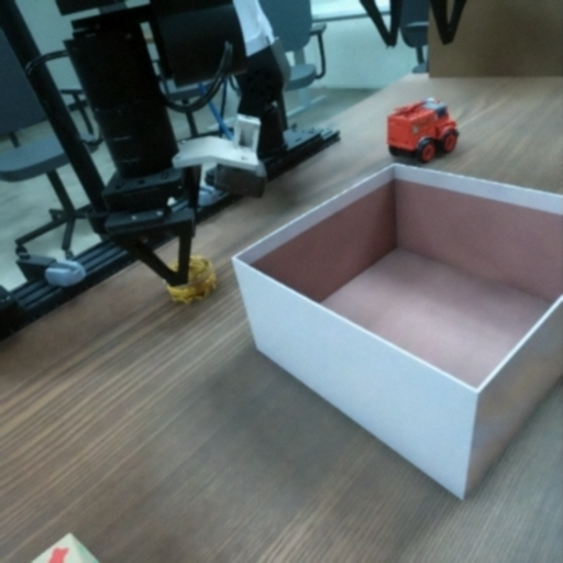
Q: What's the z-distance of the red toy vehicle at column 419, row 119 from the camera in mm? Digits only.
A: 577
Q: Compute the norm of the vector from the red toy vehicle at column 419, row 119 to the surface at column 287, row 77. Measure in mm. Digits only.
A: 189
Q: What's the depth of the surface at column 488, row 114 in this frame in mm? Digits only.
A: 728
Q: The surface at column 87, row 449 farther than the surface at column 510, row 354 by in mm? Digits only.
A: 113
